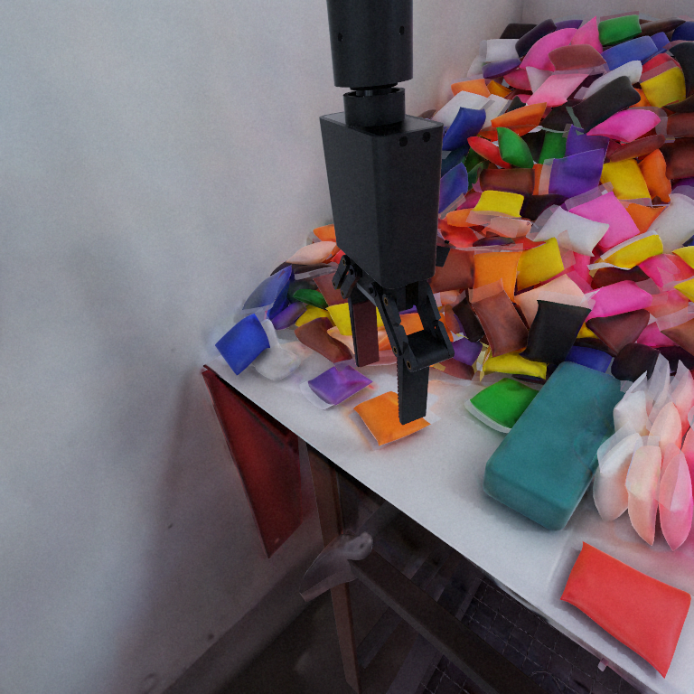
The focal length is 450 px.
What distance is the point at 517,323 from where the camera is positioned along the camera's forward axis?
1.470ft

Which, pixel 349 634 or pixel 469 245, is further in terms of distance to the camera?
pixel 349 634

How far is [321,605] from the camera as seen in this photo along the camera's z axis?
40.68 inches

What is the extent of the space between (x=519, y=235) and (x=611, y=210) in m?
0.09

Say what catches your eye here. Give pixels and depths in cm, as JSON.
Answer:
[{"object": "red bag", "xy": [633, 622], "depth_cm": 27.5}, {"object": "teal green block", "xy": [537, 468], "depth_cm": 34.1}, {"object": "blue bag", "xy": [239, 354], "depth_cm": 49.5}]

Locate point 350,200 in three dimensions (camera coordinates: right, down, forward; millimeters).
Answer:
(2, -98, 300)

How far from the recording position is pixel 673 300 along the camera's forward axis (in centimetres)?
42.0

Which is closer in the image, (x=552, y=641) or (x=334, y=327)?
(x=334, y=327)

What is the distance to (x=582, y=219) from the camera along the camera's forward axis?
47.8 centimetres

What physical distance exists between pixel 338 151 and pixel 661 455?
32.2 centimetres

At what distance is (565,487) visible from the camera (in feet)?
1.07

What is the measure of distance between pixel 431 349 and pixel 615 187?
1.146 ft

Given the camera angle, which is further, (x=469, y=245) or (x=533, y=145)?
(x=533, y=145)

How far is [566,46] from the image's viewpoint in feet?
1.85

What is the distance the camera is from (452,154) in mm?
585

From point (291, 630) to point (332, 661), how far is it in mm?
111

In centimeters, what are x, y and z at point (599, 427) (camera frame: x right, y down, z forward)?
(20.6, 6.6, 36.7)

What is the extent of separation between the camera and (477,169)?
0.54 metres
